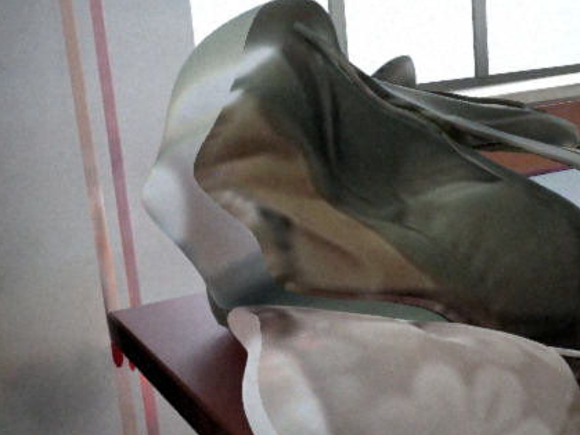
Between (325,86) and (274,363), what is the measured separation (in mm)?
190

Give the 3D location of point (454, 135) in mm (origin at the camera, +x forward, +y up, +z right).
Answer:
(617, 55, 110)

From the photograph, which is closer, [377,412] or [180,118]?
[377,412]

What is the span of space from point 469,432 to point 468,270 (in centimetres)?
13.0

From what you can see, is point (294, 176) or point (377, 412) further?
point (294, 176)

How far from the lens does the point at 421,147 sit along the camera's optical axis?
1.934 ft

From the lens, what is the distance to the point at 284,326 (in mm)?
451

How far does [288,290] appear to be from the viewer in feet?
1.572

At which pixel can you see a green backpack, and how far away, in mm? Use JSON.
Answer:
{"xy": [284, 182], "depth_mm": 517}

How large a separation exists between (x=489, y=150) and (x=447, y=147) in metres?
0.043

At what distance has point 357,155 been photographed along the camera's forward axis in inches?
21.96

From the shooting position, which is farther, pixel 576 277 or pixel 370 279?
pixel 576 277

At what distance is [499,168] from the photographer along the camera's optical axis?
23.83 inches

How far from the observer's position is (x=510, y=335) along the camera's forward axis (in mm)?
453

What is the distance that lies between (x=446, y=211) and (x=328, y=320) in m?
0.131

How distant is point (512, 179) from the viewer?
1.922 ft

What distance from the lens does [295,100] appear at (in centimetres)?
53.2

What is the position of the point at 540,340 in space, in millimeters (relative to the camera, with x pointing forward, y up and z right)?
(525, -70, 143)
